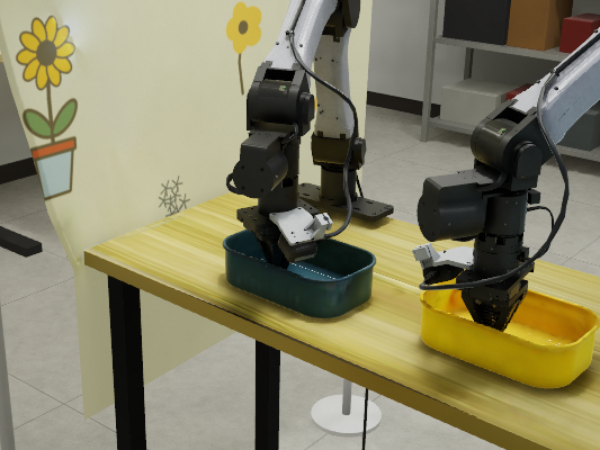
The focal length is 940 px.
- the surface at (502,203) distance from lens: 1.09 m
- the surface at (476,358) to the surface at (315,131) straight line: 0.55 m
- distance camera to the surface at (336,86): 1.50 m
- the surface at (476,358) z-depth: 1.16 m
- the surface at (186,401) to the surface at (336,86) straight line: 1.22 m
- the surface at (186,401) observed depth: 2.45 m
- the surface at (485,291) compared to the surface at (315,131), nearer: the surface at (485,291)
